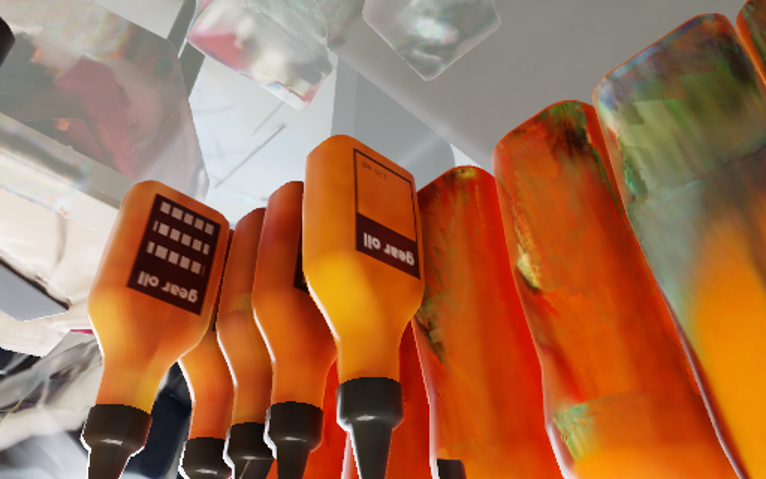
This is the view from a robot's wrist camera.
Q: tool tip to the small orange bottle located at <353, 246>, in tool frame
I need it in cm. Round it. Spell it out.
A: left one centimetre / up five centimetres / forward nine centimetres
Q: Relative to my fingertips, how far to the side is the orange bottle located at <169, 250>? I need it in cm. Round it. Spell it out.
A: left ten centimetres
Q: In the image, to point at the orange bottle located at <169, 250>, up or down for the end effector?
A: up
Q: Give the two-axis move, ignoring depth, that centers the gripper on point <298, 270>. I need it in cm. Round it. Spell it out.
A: left three centimetres / up four centimetres
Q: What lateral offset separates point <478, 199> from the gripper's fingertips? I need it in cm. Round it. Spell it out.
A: right five centimetres
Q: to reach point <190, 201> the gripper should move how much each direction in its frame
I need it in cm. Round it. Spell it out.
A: left ten centimetres / up seven centimetres / forward sixteen centimetres
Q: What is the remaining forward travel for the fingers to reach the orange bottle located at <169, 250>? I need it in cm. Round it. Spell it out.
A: fourteen centimetres
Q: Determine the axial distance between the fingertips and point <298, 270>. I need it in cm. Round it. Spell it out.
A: twelve centimetres
